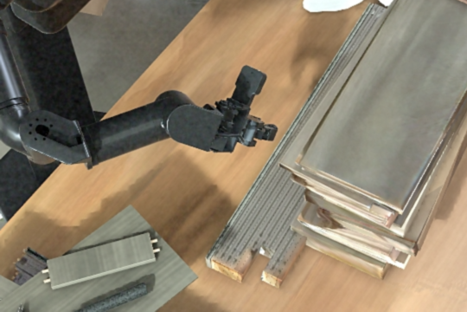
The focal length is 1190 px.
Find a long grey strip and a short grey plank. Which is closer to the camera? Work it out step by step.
Long grey strip: at (361, 22), depth ~ 285.7 cm
Short grey plank: at (121, 251), depth ~ 237.1 cm
Comparison: 237.1 < 285.7
Closer to the camera: short grey plank
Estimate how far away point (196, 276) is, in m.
2.350
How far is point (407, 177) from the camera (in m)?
2.365
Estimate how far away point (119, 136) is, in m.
2.228
